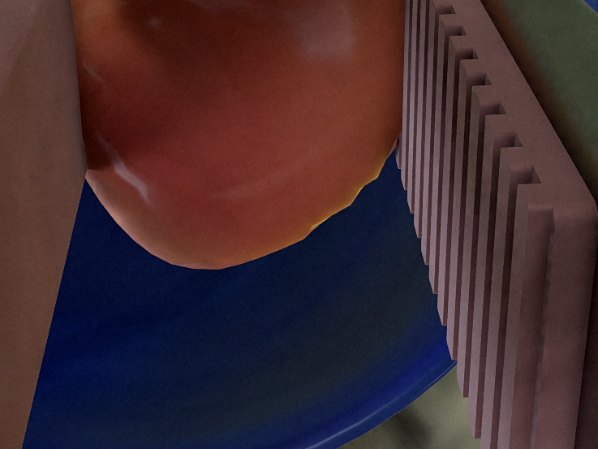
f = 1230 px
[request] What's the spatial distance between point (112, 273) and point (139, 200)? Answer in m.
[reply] About 0.09 m.
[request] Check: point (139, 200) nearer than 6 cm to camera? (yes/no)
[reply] No.
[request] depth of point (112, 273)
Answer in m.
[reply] About 0.19 m.
